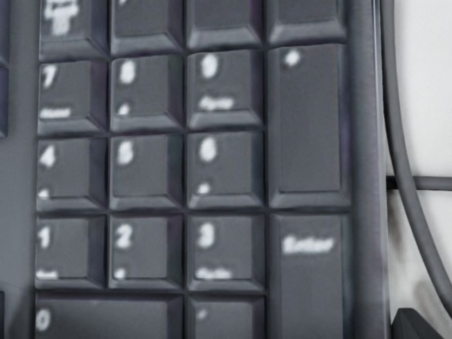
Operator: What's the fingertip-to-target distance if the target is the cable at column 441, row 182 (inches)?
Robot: 2.8
